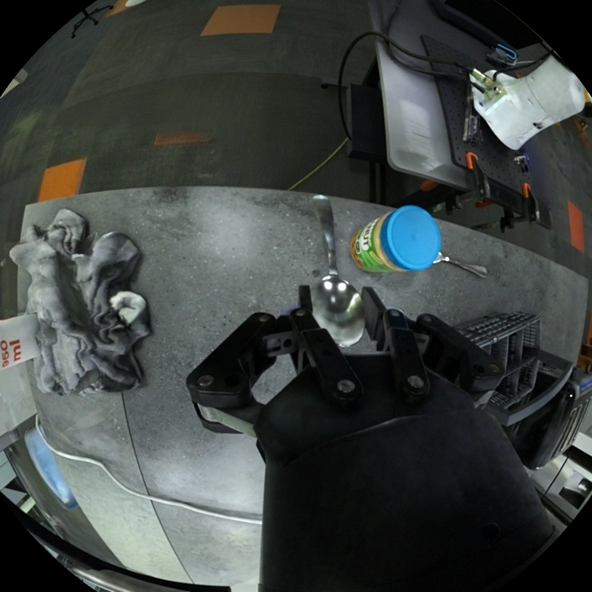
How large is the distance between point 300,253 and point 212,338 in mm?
187

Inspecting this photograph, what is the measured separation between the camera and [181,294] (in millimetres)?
352

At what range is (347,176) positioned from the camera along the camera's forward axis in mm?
1304

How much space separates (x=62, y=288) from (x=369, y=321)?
519mm

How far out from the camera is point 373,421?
0.223 feet

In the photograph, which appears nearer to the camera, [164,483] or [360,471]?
[360,471]

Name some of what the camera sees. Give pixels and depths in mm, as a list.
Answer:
- grey cloth (90, 323): 265 mm
- white cable (259, 521): 384 mm
- blue jar lid (411, 250): 242 mm
- utensil (340, 297): 177 mm
- grey cutlery basket (504, 339): 296 mm

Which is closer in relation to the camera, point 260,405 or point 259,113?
point 260,405

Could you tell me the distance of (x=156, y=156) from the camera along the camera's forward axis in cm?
119.2

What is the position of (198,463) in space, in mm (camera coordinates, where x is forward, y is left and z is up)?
(376, 191, -328)

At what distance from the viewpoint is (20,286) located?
311mm

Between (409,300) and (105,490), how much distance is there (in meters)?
0.874

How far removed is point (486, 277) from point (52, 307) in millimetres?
841

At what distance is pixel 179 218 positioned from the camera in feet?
1.124

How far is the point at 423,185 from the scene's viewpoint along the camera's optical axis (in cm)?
53.3

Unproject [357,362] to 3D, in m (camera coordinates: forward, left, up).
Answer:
(0.095, -0.025, -0.027)

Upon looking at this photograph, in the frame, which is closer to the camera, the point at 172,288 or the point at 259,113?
the point at 172,288

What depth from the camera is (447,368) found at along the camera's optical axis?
110 millimetres
